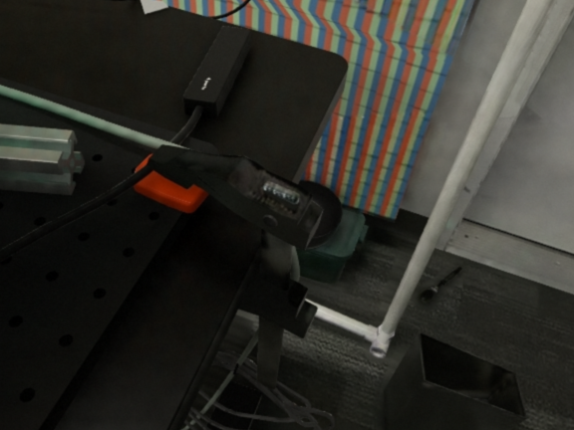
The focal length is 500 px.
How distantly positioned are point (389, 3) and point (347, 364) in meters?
0.793

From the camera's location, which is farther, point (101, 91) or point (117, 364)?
point (101, 91)

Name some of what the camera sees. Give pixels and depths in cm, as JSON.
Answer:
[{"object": "black hub", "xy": [223, 48], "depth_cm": 36.8}, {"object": "black open-top container", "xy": [425, 383], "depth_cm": 85.0}]

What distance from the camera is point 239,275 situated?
0.266 metres

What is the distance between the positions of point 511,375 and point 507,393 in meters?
0.046

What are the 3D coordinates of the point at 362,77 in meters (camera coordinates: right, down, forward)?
(0.153, -0.280, 0.997)

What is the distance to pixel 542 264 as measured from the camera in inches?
54.62

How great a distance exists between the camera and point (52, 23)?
1.307ft

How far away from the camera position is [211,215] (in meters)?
0.290

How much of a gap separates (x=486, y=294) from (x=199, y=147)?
1.204 metres

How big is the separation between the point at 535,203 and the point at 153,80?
4.084 feet

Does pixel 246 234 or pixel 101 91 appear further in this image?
pixel 101 91

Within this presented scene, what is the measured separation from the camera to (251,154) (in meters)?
0.323

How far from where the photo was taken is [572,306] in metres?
1.312

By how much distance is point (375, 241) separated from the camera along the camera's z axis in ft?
4.624

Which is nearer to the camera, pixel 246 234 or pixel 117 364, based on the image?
pixel 117 364

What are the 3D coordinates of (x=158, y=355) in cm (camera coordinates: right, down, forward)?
(-6.0, 6.6, 23.6)

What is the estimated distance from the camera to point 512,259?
1.392 m
